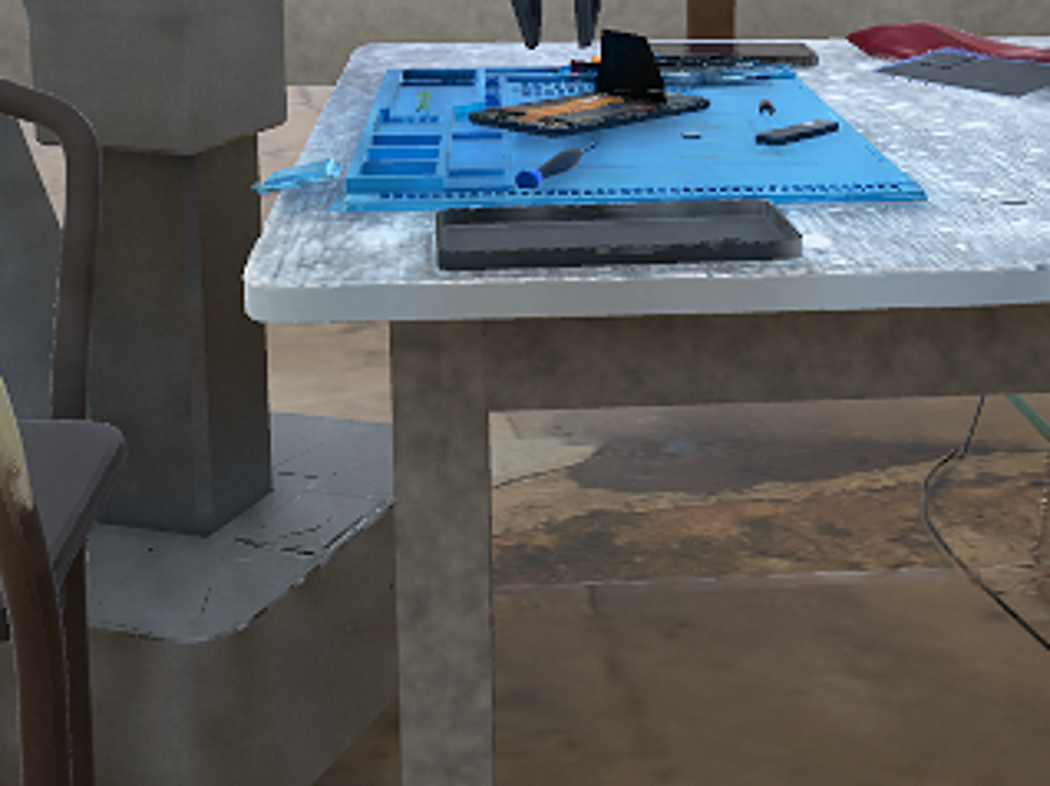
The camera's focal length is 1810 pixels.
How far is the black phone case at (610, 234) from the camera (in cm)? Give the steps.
Real size ≈ 17.3 cm
Endpoints: (435, 240), (795, 228)
Size in pixels = √((795 − 435)² + (240 − 228)²) = 360 px
Depth = focal length × real size ÷ size in pixels = 1810 × 17.3 ÷ 360 = 87.0 cm
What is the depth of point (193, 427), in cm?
157.6
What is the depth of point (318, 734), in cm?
154.6
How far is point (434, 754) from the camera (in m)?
0.90
